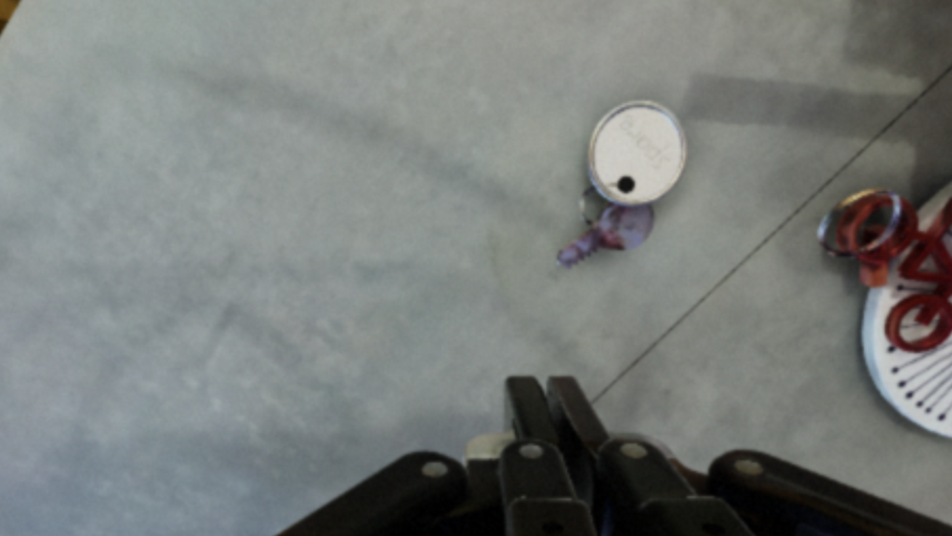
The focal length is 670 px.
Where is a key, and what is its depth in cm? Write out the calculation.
Pixel: (629, 156)
Edge pixels: (610, 249), (651, 101)
Size in the image = sqrt((651 - 610)**2 + (249 - 101)**2) = 154 px
Physical size ~ 4.6 cm
Depth = focal length * physical size / size in the image = 670 * 4.6 / 154 = 20.0 cm
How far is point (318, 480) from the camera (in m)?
0.256
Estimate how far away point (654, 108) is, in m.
0.206
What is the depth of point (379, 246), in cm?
22.4
